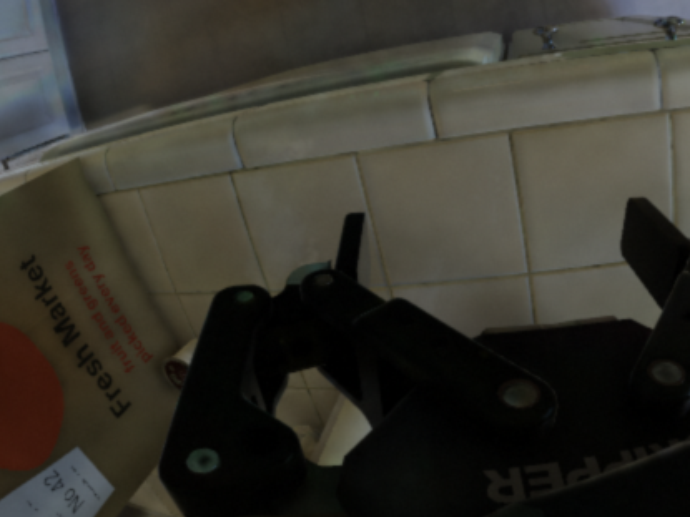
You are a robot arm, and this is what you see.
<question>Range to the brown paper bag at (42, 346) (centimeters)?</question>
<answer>Around 39 centimeters.</answer>
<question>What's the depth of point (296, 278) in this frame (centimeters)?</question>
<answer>13 centimeters or so.</answer>
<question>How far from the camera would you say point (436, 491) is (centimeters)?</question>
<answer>7 centimeters.</answer>
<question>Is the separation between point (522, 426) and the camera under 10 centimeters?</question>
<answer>yes</answer>
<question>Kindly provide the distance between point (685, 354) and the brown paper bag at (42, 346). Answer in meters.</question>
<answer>The distance is about 0.46 meters.</answer>
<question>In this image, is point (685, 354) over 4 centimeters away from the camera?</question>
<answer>yes</answer>
